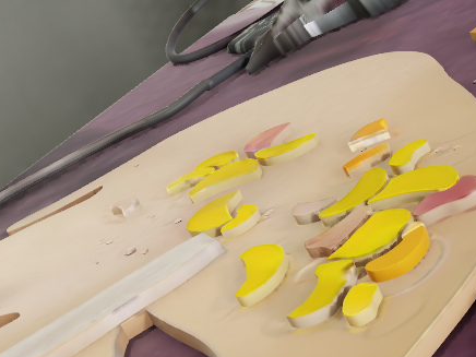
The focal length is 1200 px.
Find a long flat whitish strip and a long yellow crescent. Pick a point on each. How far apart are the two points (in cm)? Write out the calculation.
Long flat whitish strip: pixel (111, 309), depth ≈ 37.4 cm
Long yellow crescent: pixel (440, 178), depth ≈ 34.4 cm
Difference in the image plane ≈ 10.4 cm
Depth difference = 37.4 − 34.4 = 3.0 cm
Total distance = √(difference in the image plane² + depth difference²) = √(10.4² + 3.0²) = 10.8 cm
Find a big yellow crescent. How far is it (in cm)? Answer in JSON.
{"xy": [262, 277], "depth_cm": 34.2}
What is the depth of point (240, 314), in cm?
33.6
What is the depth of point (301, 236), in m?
0.366
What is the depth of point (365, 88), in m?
0.473
